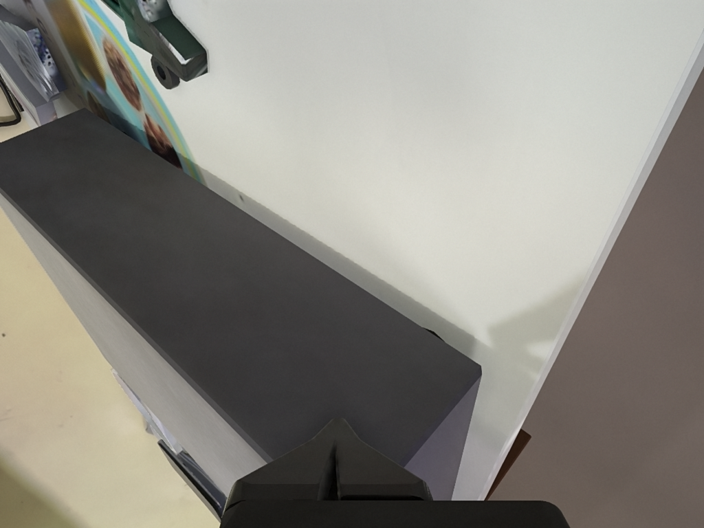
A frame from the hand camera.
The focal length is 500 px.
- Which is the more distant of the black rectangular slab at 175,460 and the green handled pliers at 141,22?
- the black rectangular slab
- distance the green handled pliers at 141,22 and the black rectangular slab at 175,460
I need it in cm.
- 67.0 centimeters
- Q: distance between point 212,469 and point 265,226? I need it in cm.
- 20.3 centimeters
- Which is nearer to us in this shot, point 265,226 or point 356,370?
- point 356,370
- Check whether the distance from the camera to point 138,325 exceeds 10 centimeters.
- yes
